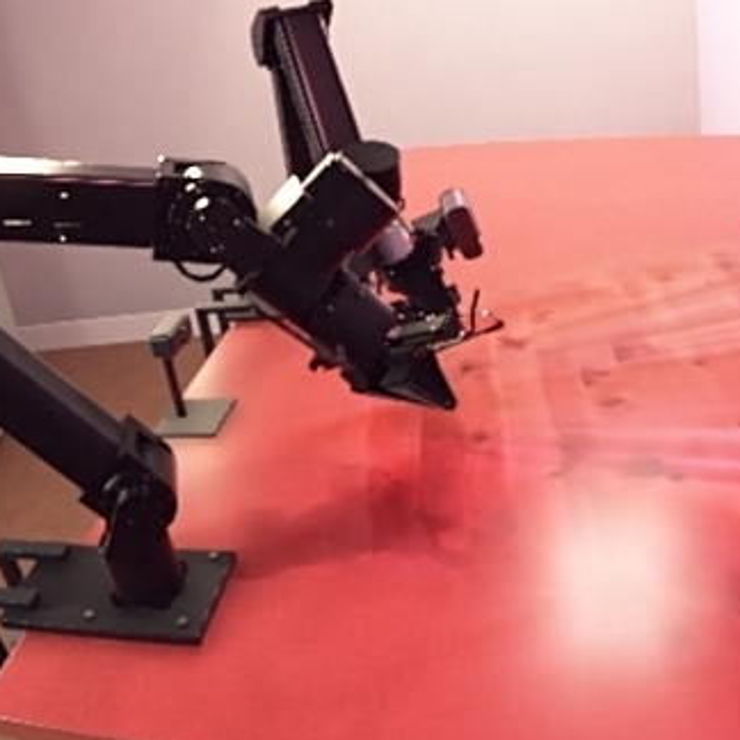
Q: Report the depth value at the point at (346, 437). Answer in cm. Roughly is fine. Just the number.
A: 95
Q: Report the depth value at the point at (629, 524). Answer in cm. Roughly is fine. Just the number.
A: 76
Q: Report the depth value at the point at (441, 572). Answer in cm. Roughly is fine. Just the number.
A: 74
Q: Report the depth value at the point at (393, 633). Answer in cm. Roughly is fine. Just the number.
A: 68
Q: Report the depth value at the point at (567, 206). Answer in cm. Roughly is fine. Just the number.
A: 152
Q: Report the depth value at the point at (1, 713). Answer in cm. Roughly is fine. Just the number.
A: 65
